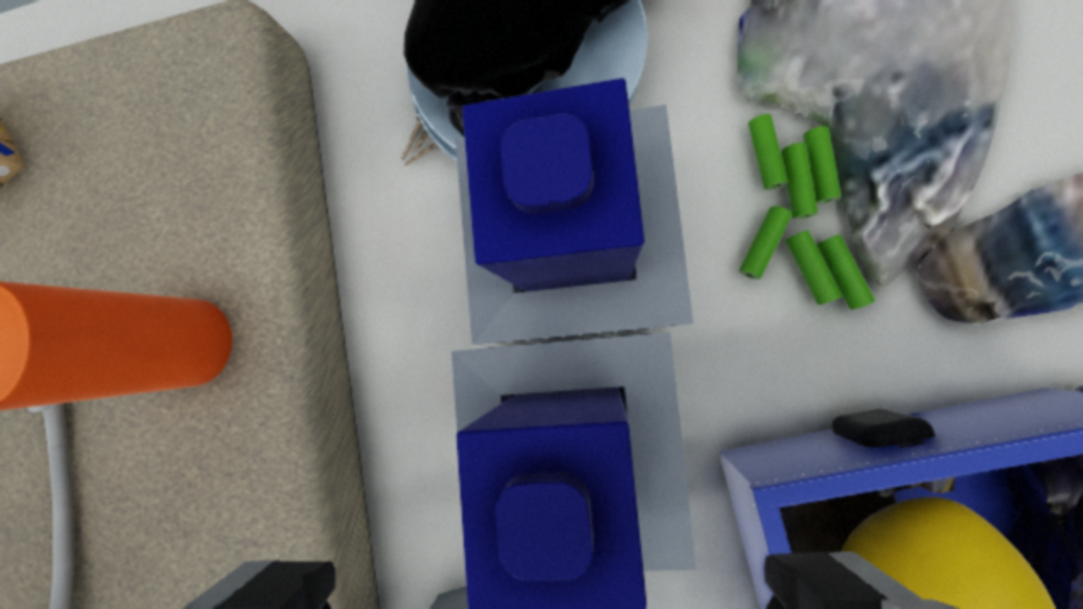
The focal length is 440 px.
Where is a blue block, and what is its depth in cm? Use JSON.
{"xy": [538, 197], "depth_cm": 11.6}
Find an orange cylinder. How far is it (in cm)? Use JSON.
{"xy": [95, 335], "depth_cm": 17.7}
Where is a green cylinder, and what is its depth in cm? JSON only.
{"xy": [809, 252], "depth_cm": 23.7}
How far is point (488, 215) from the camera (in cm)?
12.6
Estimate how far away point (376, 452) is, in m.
0.28
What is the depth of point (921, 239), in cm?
23.2
